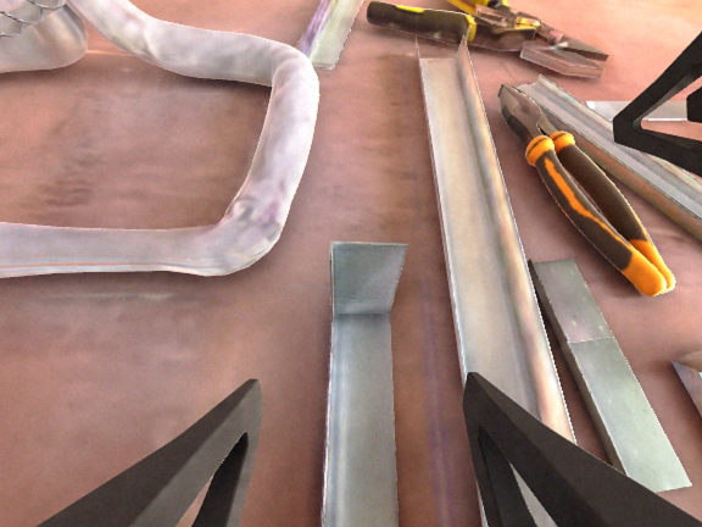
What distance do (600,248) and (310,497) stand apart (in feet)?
0.761

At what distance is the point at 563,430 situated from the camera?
16.7 centimetres

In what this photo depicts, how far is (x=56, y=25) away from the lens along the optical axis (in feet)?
0.953

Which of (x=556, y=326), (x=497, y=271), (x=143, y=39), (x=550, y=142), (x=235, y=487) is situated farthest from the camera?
(x=143, y=39)

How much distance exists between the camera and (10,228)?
218 mm

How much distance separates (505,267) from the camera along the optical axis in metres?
0.233

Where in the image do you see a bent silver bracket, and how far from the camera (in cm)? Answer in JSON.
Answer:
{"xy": [352, 317], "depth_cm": 21.7}

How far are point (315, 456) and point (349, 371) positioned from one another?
0.046 meters

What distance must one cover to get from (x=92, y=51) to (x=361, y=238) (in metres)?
0.371

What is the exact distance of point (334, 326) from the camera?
21.5 cm

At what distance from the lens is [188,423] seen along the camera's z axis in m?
0.191

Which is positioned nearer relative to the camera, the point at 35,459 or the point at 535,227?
the point at 35,459

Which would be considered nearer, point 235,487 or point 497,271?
point 235,487

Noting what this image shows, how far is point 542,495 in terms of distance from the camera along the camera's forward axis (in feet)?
0.209

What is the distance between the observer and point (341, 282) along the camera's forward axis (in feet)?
0.622

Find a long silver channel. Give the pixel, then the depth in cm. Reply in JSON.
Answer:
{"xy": [474, 199], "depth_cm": 26.3}

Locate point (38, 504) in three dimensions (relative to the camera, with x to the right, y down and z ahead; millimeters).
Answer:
(-150, 116, 175)

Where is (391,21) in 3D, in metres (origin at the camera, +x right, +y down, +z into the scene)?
(0.044, -0.256, 0.372)

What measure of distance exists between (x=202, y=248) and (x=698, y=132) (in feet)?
1.356
